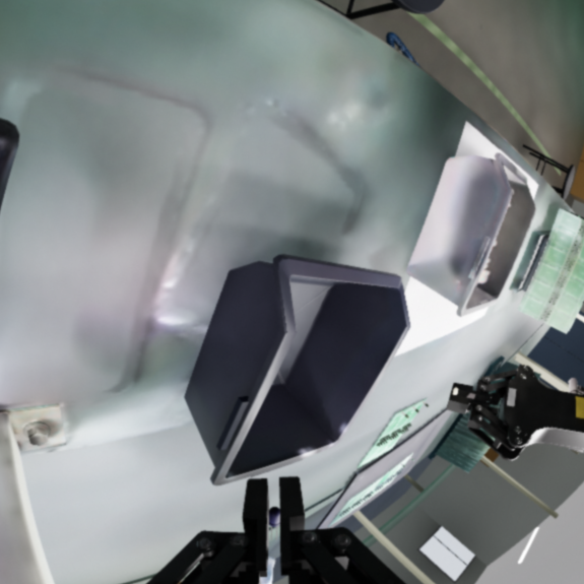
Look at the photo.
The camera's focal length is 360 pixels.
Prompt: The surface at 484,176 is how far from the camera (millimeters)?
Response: It's 289 mm away.

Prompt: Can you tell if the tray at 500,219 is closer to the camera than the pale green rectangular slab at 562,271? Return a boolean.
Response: true

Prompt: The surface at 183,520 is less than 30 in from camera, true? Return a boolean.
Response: true

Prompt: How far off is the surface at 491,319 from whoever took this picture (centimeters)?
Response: I'd say 79.5 cm.

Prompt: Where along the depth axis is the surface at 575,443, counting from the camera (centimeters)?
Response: Roughly 22.8 cm.

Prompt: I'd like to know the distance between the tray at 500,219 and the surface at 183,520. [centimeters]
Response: Approximately 48.1 cm.

